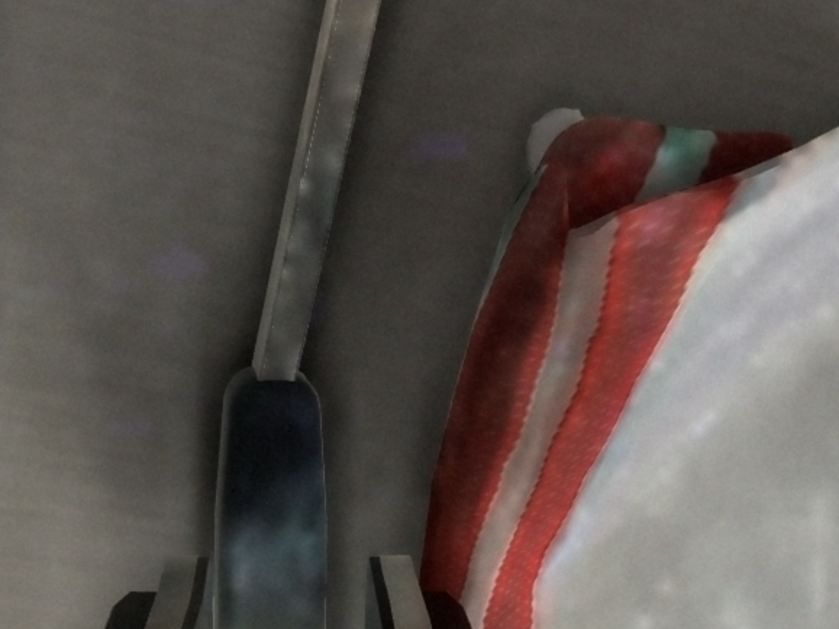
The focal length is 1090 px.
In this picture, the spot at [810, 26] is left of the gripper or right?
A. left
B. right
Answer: B
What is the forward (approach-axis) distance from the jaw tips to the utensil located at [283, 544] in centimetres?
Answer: 0.7 centimetres
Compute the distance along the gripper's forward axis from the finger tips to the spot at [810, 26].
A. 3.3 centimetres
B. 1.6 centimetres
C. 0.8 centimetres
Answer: A
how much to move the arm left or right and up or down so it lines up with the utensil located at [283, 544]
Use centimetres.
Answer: Left: 0.1 centimetres, up: 0.9 centimetres
